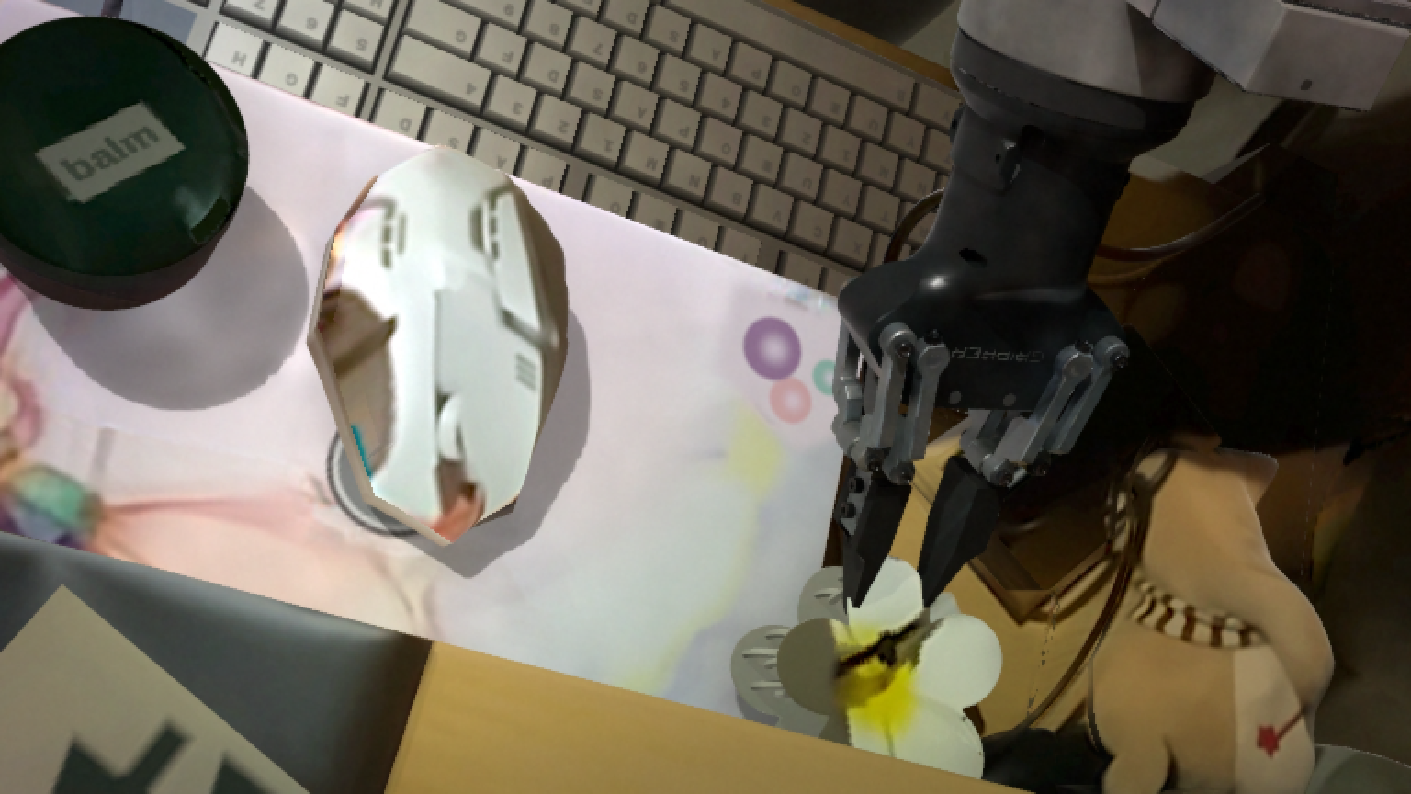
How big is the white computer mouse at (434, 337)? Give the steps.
Physical span ≈ 12.1 cm
Opposite edges: (377, 509), (491, 167)
Apparent span = √((491 − 377)² + (509 − 167)²) = 360 px
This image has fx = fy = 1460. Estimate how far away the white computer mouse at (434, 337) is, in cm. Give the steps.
Depth = focal length × physical span / apparent span = 1460 × 12.1 / 360 = 49.1 cm
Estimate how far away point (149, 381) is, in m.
0.47
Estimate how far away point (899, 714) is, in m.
0.50
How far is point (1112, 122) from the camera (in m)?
0.39
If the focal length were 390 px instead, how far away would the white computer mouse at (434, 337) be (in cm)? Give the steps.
Depth = focal length × physical span / apparent span = 390 × 12.1 / 360 = 13.1 cm
